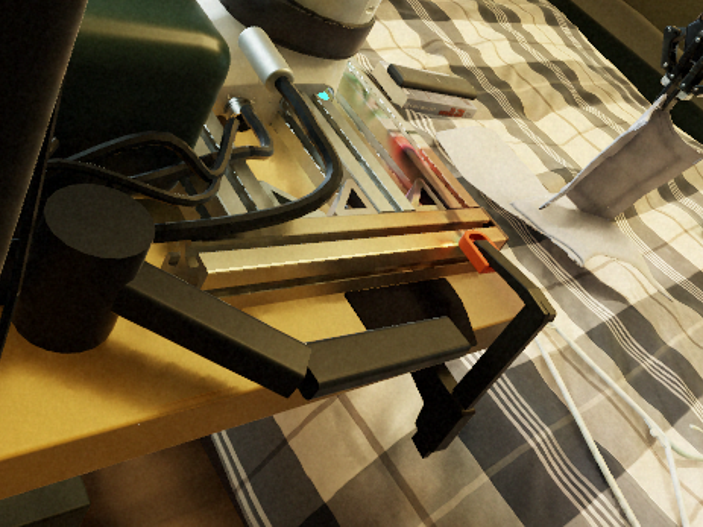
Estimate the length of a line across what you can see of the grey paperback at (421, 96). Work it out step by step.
Real span ≈ 18.4 cm
Endpoints: (372, 73), (465, 118)
Span in the image = √((465 - 372)² + (118 - 73)²) = 103 px
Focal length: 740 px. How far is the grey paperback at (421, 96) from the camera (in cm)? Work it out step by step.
Depth = focal length × real span / span in the image = 740 × 18.4 / 103 = 132.2 cm
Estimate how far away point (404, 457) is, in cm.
71.6
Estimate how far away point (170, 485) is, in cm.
121.6
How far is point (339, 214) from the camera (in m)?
0.506
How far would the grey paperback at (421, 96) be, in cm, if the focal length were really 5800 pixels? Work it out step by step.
Depth = focal length × real span / span in the image = 5800 × 18.4 / 103 = 1036.1 cm
